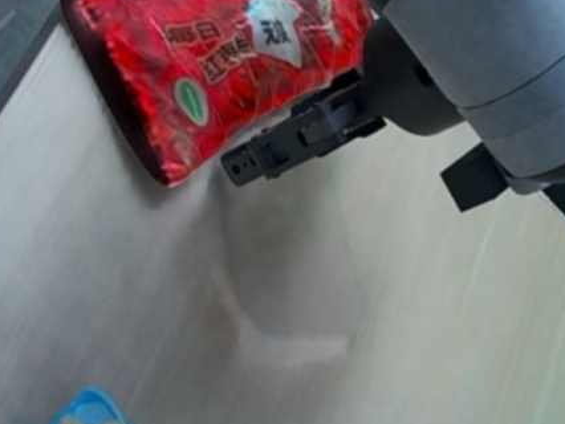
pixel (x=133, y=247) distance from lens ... 98.2 cm
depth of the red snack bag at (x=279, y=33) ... 107.9 cm
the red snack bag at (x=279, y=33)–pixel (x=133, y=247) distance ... 18.1 cm
